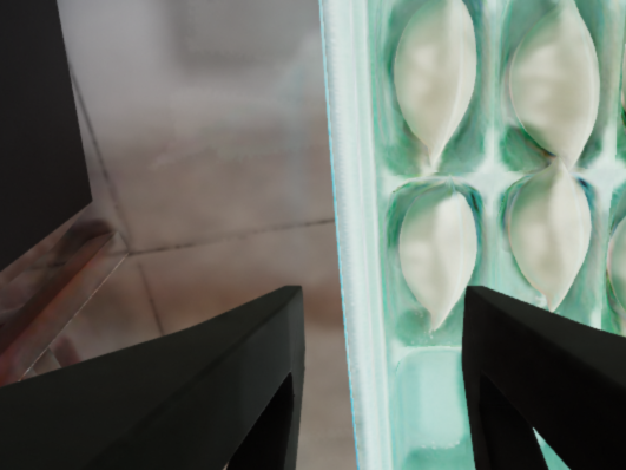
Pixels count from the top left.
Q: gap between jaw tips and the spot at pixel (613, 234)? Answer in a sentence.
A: The distance from the fingertips to the spot at pixel (613, 234) is 5.1 in.
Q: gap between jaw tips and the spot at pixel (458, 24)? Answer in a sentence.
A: The distance from the fingertips to the spot at pixel (458, 24) is 3.8 in.
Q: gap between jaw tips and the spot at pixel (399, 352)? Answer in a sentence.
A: The distance from the fingertips to the spot at pixel (399, 352) is 4.7 in.
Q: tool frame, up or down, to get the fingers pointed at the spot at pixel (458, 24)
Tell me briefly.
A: Shift up.
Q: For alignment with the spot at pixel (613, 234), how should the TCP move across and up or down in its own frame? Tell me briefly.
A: Go 3.1 in right and 1.1 in down.
